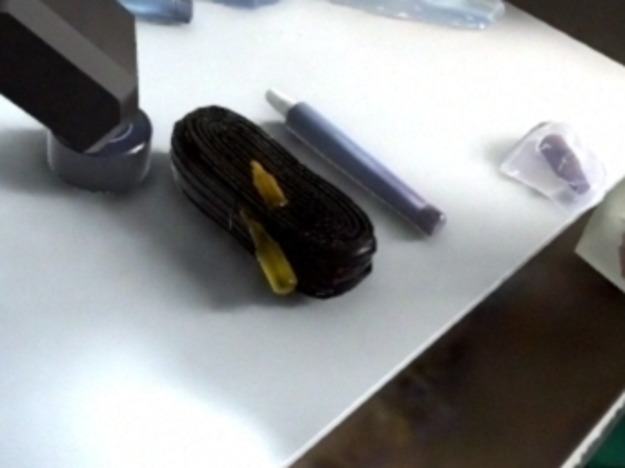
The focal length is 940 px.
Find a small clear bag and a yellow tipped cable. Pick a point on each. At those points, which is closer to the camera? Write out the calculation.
Small clear bag: at (567, 181), depth ~ 50.0 cm
Yellow tipped cable: at (272, 206), depth ~ 41.1 cm
Compare the depths: 41.1 < 50.0
Closer to the camera: yellow tipped cable
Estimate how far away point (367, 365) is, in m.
0.403
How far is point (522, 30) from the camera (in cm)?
62.8
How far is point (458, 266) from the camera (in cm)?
45.7
